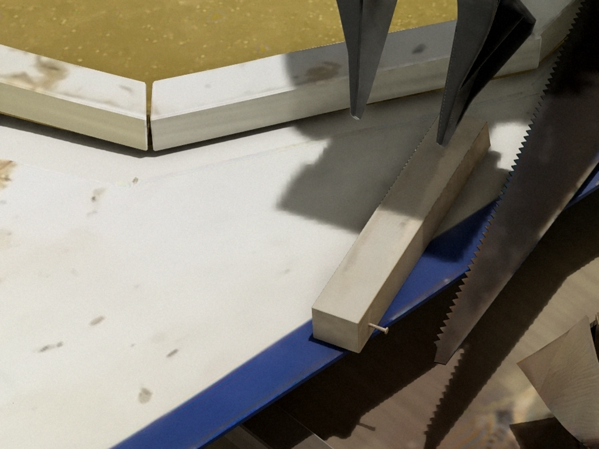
Work out how far the hand saw located at x=522, y=206 is from the camera's viewpoint. Report lengths in cm. Answer in JSON.
Answer: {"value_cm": 128}
Work out how far the point at x=17, y=192 is from the camera's viewpoint. Report lengths in cm. Answer in JSON.
Answer: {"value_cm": 132}
Work out how far the light wooden block located at x=422, y=182 is from the camera's viewpoint. Report lengths in cm. Answer in JSON.
Answer: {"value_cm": 128}
Work out how far the point at x=539, y=273 is from the camera's viewpoint. Report lengths in cm. Answer in JSON.
Answer: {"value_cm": 135}
Work out how far the point at x=183, y=226 is from the camera's viewpoint. Report lengths in cm. Answer in JSON.
Answer: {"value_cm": 130}
Work out how far the point at x=123, y=220 is from the camera's viewpoint. Report lengths in cm. Answer in JSON.
Answer: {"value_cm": 130}
